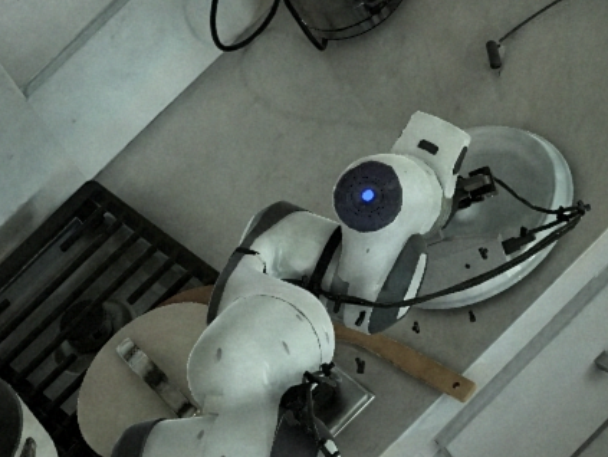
Q: distance between the wooden spatula near (401,357) and the spot at (403,71), in metres? Use a full sentence. The actual distance between the wooden spatula near (401,357) and the spot at (403,71) is close to 0.42m.
Camera-to-wooden spatula near (401,357) range, in metres? Use a full sentence. As far as I can tell, the wooden spatula near (401,357) is 3.95m from the camera.
For this image, determine the depth of the spot at (173,104). Measure in metres. Use a full sentence. The spot at (173,104) lies at roughly 4.36m from the camera.
What's the z-distance of the spot at (108,387) from the camera, in metres? Use a full sentence. In camera coordinates, the spot at (108,387) has a depth of 4.02m.
i need the depth for the spot at (176,131)
Measure in metres. Use a full sentence. The depth of the spot at (176,131) is 4.33m.
How far does the camera sit from the spot at (308,132), in metres? Use a full sentence. The photo places the spot at (308,132) at a depth of 4.23m.
What depth does the camera see the spot at (403,71) at, in metres? Use a full sentence. From the viewpoint of this photo, the spot at (403,71) is 4.23m away.
Work out how far the spot at (173,104) is from the spot at (176,131). Measure in metres. Use a full sentence. Between the spot at (173,104) and the spot at (176,131), the distance is 0.05m.
